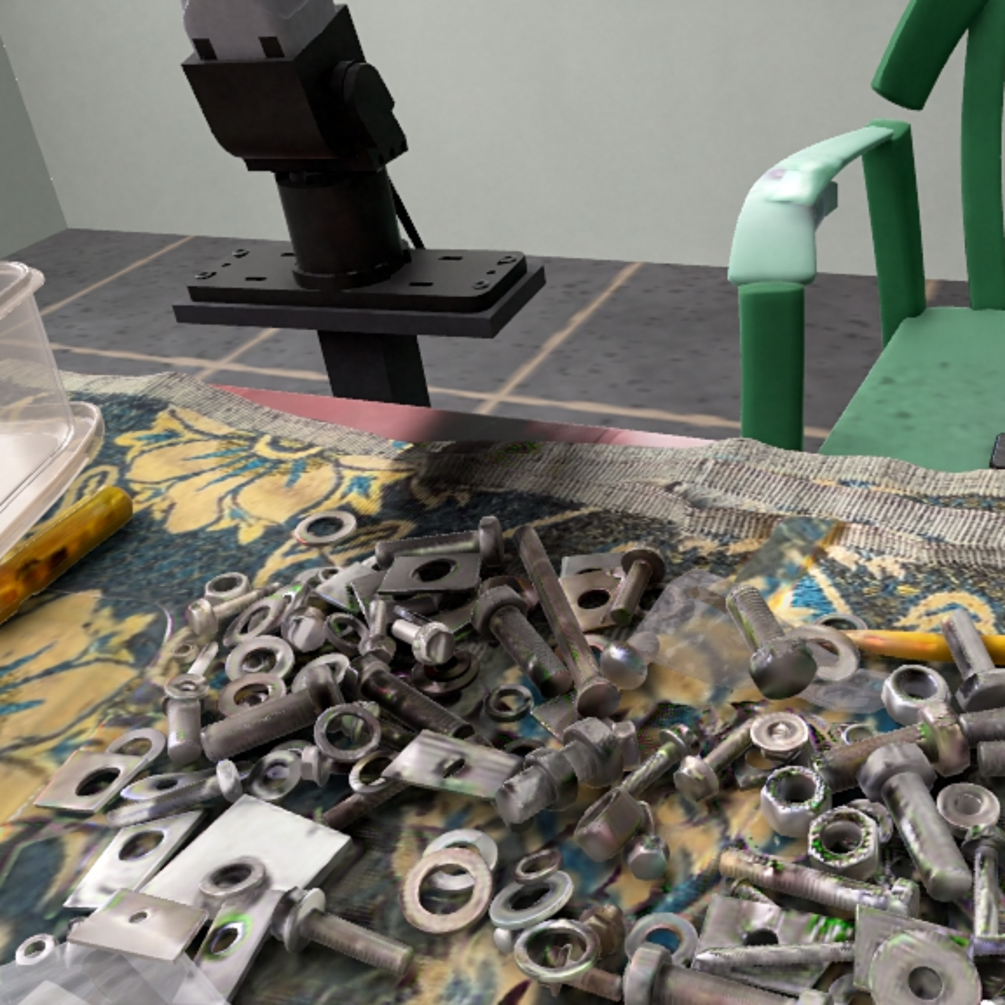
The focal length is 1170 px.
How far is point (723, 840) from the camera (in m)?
0.31
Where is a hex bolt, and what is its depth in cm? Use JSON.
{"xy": [970, 646], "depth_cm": 34.5}
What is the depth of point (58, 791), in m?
0.35
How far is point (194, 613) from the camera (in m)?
0.41
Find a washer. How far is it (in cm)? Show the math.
Position in the image: (533, 915)
Edges: (488, 912), (572, 892)
Apparent size = √((572 - 488)² + (912 - 892)²) = 86 px
Real size ≈ 2.2 cm
Depth = focal length × real size / apparent size = 1170 × 2.2 / 86 = 29.9 cm
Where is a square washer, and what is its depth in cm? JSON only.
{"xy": [433, 749], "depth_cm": 33.1}
